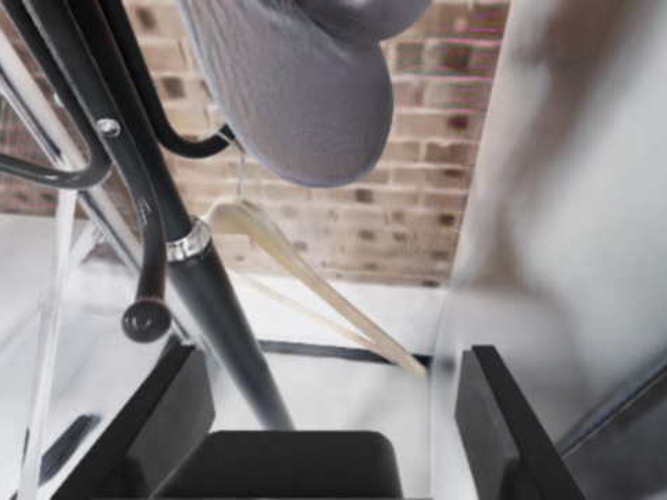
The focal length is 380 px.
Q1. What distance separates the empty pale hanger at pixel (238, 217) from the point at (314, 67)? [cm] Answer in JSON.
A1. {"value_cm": 25.9}

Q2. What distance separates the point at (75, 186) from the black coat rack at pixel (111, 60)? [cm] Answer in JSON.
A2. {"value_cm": 12.0}

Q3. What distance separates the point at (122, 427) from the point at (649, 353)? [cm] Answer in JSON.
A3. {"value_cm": 21.4}

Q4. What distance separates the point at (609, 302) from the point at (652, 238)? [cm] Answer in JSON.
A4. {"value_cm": 4.9}

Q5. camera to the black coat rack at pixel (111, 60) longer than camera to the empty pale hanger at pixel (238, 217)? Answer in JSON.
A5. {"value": false}

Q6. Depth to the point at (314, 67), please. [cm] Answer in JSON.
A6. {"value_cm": 14.7}

